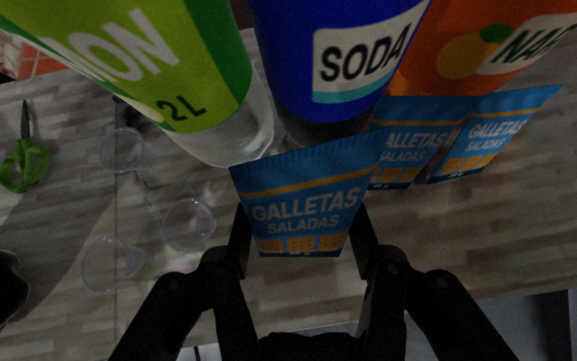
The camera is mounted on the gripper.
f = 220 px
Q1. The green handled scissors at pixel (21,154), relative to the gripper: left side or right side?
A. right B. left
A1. B

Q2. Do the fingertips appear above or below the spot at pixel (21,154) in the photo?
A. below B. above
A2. A

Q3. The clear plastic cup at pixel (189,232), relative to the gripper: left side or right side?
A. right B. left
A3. B

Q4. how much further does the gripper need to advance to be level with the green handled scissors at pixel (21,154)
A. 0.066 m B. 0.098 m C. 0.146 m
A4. C

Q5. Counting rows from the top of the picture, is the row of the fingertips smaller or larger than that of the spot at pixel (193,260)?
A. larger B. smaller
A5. B

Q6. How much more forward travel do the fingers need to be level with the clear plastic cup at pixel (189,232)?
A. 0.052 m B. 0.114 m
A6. A

